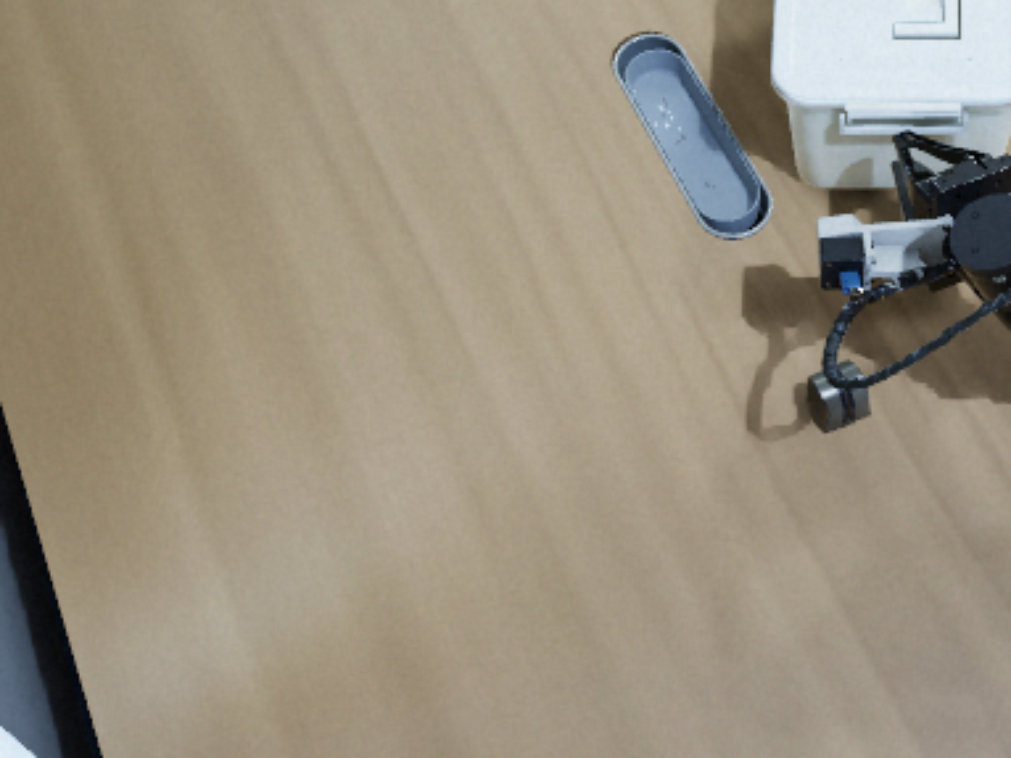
Let's figure out how wide the grey oval tray @ (663, 106) is.
Answer: 0.07 m.
